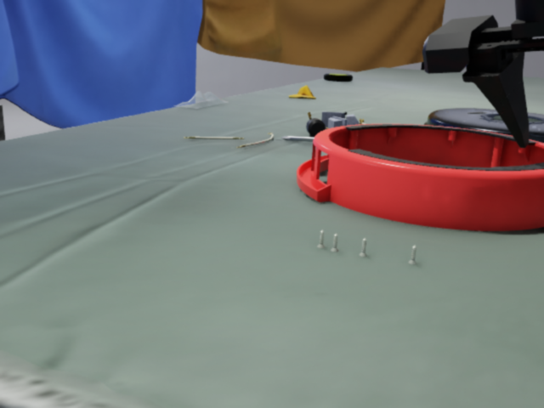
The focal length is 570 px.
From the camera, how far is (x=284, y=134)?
2.504ft

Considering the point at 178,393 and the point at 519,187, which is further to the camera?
the point at 519,187

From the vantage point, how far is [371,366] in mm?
239

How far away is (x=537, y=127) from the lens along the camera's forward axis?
0.714 meters

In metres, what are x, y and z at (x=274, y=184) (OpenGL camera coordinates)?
(0.003, 0.017, -0.513)

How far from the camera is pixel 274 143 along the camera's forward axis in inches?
27.66

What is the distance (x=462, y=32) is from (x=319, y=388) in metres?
0.307

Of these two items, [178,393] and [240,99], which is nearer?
[178,393]

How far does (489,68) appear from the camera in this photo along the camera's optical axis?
1.393 ft

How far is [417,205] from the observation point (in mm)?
416

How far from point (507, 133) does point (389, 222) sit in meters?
0.339

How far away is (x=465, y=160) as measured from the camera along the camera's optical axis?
0.607 metres

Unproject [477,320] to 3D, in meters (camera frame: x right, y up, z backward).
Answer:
(0.101, -0.057, -0.283)

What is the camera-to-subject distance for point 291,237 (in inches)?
15.13

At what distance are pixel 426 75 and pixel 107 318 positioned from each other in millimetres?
2004

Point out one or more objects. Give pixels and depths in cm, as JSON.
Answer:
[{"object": "clear plastic wrap", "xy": [197, 99], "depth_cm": 98.3}, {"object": "red plastic ring", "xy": [387, 176], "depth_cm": 42.2}]

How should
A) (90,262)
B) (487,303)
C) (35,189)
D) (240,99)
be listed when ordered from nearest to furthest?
(487,303), (90,262), (35,189), (240,99)

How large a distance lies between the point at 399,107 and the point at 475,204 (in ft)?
2.409
